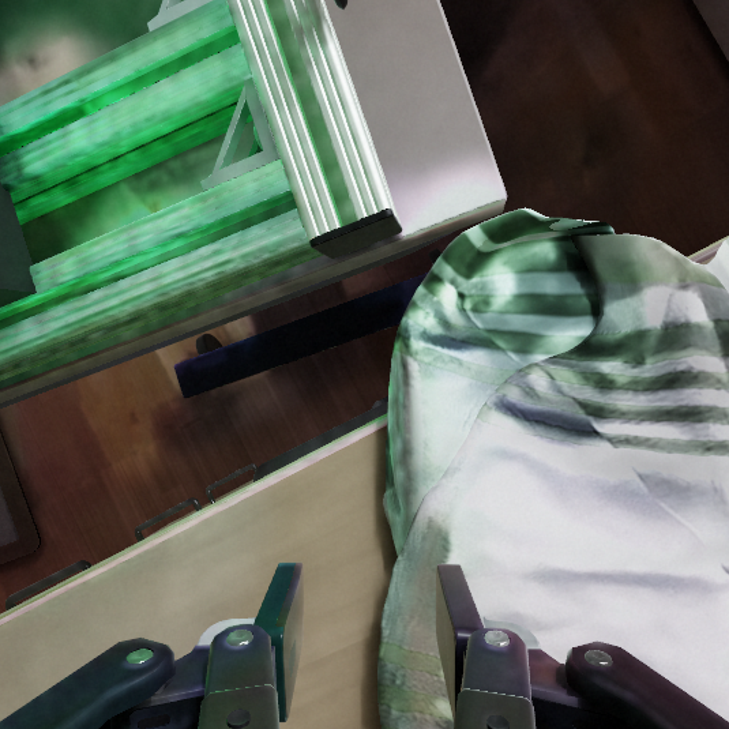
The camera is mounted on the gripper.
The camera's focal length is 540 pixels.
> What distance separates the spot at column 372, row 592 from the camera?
7.9 in.
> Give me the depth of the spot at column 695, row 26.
39.0 in.
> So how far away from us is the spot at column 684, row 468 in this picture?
6.8 in.
